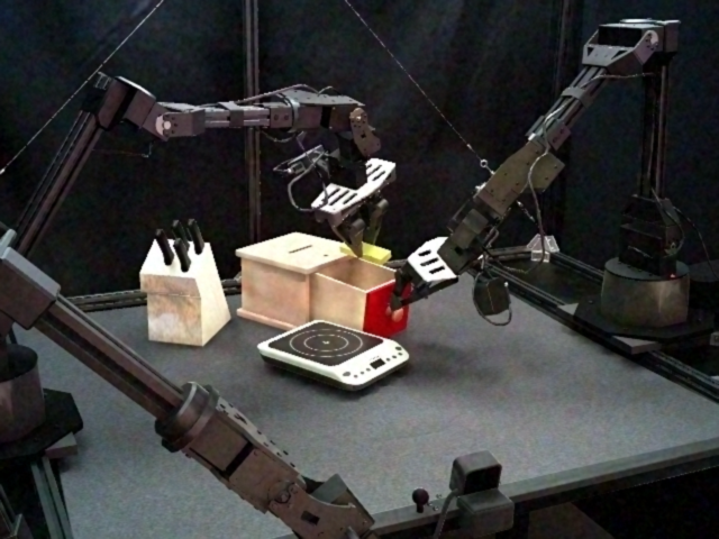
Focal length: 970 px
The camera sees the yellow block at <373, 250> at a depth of 1.45 meters.
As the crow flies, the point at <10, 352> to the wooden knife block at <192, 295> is 0.33 meters.
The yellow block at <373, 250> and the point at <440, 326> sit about 0.18 meters from each other.
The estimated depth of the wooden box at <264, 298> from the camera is 1.52 meters.
